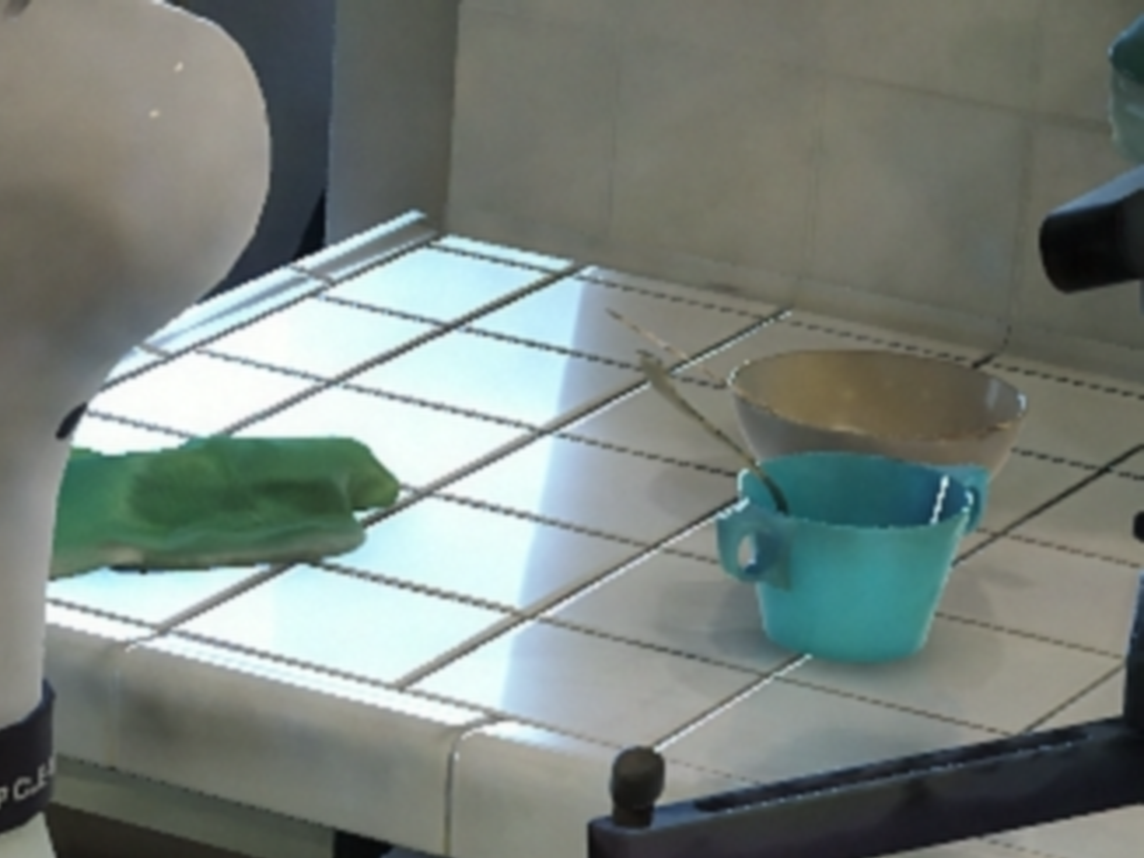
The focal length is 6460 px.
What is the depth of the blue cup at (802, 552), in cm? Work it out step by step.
True span ≈ 10.2 cm
Edge pixels: (717, 543), (951, 568)
Apparent span = √((951 - 717)² + (568 - 543)²) = 235 px
Distance from the camera = focal length × true span / apparent span = 6460 × 10.2 / 235 = 280.4 cm
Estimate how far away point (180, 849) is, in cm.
288.5
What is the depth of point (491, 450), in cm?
289.9
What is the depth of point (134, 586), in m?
2.71
